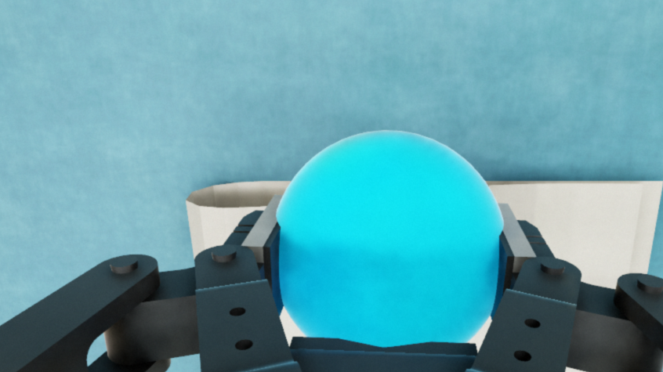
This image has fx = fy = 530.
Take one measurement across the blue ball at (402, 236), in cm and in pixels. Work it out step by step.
Actual span ≈ 5.3 cm
Edge pixels: (279, 243), (500, 232)
Span in the image = √((500 - 279)² + (243 - 232)²) = 221 px
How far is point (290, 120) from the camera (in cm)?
24.5
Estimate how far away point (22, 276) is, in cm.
27.4
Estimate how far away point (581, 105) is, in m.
0.240
